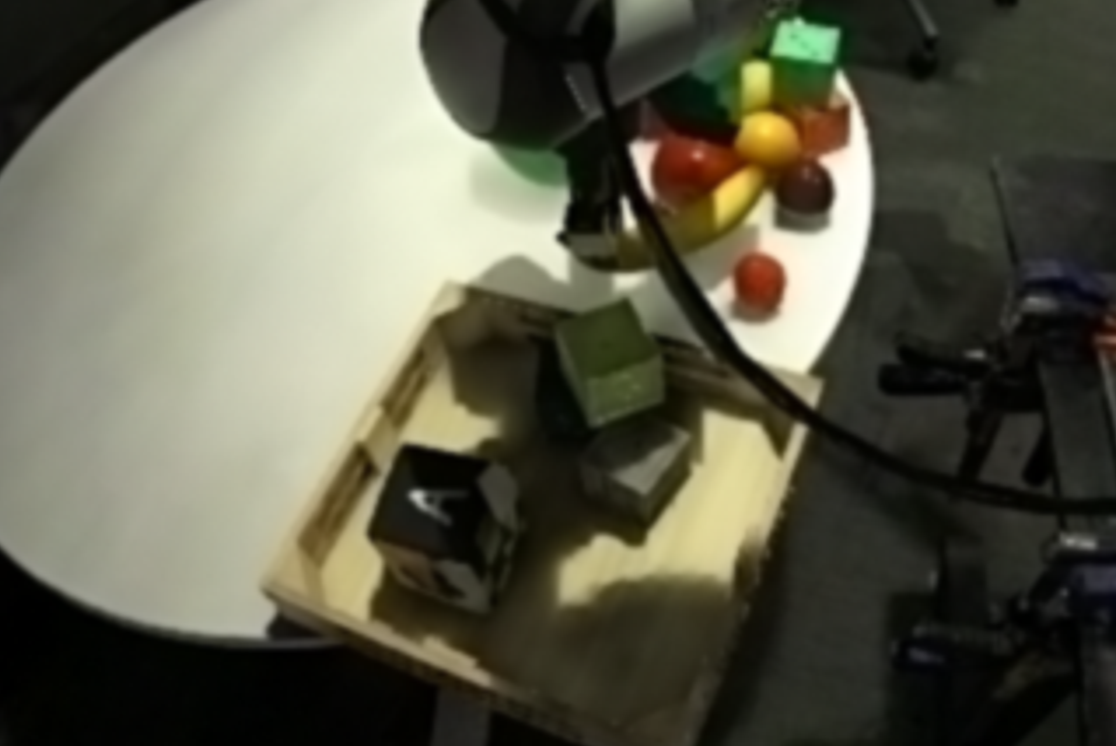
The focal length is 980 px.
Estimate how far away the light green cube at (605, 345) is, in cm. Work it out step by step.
Physical size ≈ 7.4 cm
Endpoints: (591, 308), (630, 412)
Apparent size = sqrt((630 - 591)^2 + (412 - 308)^2) = 111 px
Depth = focal length * physical size / apparent size = 980 * 7.4 / 111 = 65.3 cm
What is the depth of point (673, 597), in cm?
63.8
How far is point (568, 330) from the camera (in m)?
0.638
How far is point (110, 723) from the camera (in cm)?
145.7
